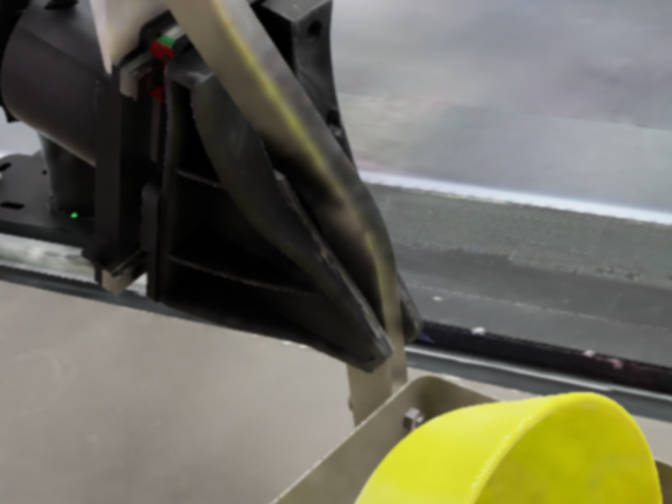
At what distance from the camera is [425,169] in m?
0.732

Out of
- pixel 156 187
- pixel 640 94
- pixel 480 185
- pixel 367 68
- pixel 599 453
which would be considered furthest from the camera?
pixel 367 68

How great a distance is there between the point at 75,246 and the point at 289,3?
1.095ft

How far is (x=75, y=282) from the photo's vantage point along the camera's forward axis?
692 millimetres

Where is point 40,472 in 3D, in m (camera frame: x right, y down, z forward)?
(-0.122, 0.092, 0.539)

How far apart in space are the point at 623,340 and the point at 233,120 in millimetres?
262

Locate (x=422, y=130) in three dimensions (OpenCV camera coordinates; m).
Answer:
(0.052, -0.073, 0.775)

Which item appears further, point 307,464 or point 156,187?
point 307,464

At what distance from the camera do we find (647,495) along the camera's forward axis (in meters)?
0.366

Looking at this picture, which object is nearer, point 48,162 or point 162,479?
point 162,479

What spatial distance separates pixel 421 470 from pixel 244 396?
0.263 metres

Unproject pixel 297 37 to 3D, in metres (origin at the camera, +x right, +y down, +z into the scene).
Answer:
(-0.012, -0.065, 0.395)

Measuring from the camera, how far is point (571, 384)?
57.5 centimetres

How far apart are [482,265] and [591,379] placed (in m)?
0.090

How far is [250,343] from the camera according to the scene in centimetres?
60.5

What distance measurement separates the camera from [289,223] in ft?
1.313

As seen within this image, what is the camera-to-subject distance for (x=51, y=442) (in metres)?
0.556

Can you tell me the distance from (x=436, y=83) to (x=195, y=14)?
51.5cm

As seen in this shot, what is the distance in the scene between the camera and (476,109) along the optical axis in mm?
792

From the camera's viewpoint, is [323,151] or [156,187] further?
[156,187]

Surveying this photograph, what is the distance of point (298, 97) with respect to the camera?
0.354m

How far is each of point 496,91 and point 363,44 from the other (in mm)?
126

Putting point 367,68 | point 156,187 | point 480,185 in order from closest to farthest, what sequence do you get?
1. point 156,187
2. point 480,185
3. point 367,68
